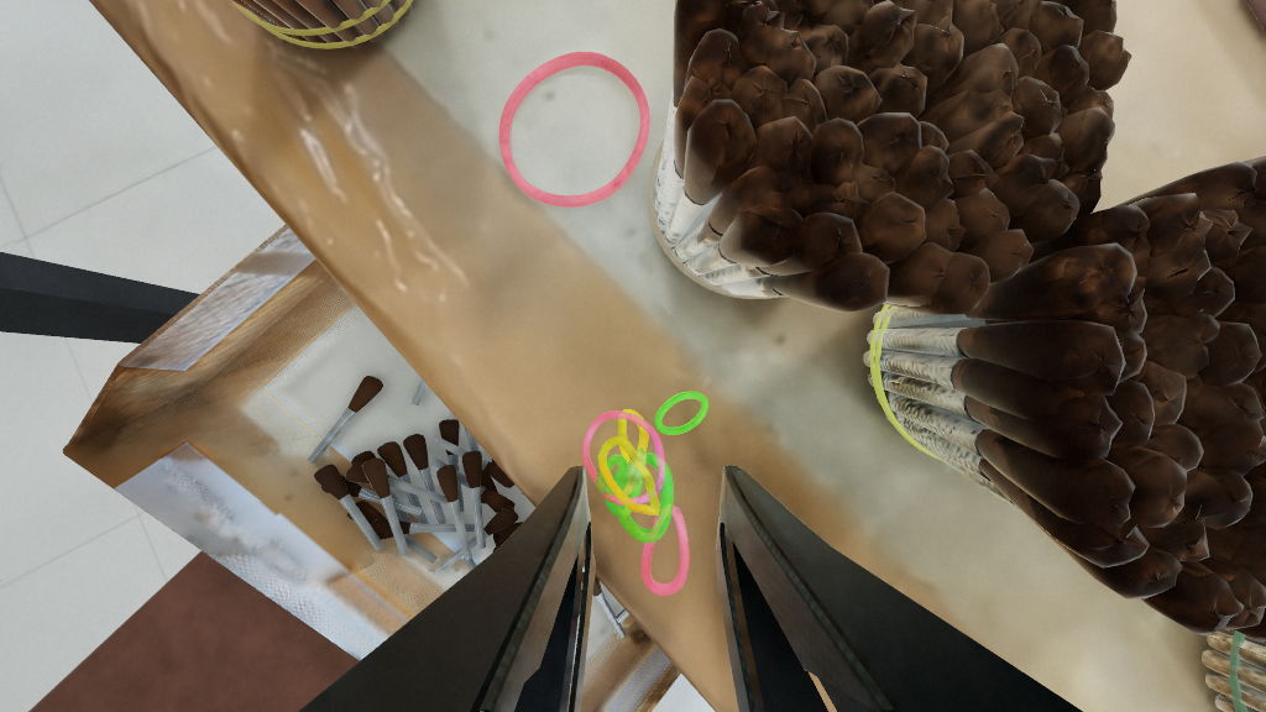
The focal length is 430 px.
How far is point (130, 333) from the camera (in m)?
0.395
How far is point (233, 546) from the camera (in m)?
0.222
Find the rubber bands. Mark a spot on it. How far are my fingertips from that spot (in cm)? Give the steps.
Where the fingertips would meet: pixel (651, 492), depth ≈ 9.8 cm
Rubber bands: pixel (637, 459), depth ≈ 10.1 cm
Ahead = object depth - fingertip depth = 10.1 - 9.8 = 0.3 cm
Right of the fingertips ≈ -0.3 cm
Down from the fingertips ≈ -0.6 cm
Distance = sqrt(ahead^2 + right^2 + down^2) = sqrt(0.3^2 + (-0.3)^2 + (-0.6)^2) = 0.7 cm
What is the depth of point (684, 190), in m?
0.077
